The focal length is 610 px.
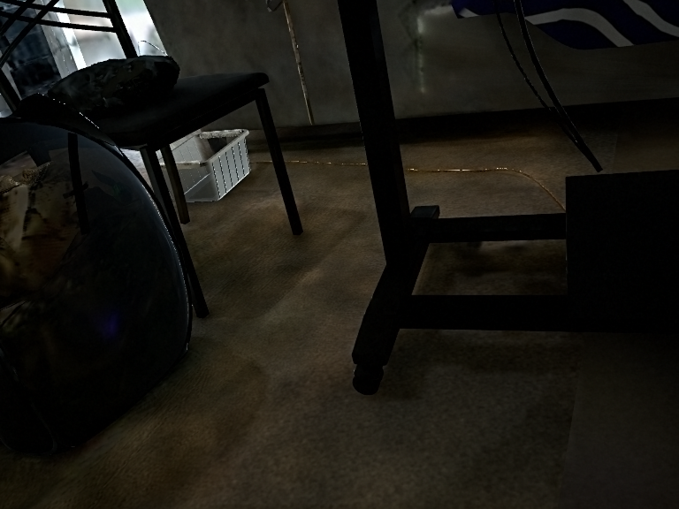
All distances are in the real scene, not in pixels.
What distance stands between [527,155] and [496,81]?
25.9 cm

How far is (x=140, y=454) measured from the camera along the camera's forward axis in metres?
1.11

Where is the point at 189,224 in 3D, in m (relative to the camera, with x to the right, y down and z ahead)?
(-0.491, -0.097, 2.012)

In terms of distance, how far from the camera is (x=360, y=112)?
113.3cm

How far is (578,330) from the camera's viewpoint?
104.1 centimetres

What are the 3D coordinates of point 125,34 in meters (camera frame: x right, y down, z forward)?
(-0.602, -0.622, 1.731)

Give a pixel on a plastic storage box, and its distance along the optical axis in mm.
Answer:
(212, 166), 2088 mm

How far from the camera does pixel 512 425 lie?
1.00 m

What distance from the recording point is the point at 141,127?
4.225 ft

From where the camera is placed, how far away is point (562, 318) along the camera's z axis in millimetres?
1045

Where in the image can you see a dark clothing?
[150,80]

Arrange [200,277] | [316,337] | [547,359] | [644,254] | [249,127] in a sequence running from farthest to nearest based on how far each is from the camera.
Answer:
[249,127] → [200,277] → [316,337] → [547,359] → [644,254]

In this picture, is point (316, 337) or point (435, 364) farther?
point (316, 337)

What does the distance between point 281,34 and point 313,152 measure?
1.576 feet

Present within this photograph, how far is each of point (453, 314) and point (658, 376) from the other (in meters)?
0.35

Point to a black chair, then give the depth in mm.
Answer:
(222,90), 1458 mm

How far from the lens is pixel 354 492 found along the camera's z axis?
94.7 centimetres

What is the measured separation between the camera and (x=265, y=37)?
2.13 meters

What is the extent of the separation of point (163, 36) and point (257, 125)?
1.526ft

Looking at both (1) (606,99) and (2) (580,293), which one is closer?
(2) (580,293)
